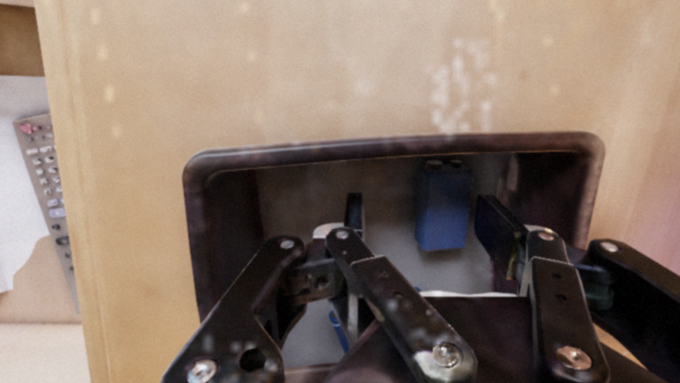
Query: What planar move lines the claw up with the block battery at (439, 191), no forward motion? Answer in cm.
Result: 1.2cm to the right, 0.6cm up.
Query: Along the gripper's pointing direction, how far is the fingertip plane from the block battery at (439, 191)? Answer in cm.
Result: ~0.7cm.
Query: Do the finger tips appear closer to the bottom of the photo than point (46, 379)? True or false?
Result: False.
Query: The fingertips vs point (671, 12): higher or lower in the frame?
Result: Lower.
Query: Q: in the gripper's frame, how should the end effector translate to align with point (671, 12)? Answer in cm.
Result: 13.8cm to the right, 9.5cm up.
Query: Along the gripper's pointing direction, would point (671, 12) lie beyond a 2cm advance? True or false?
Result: True.
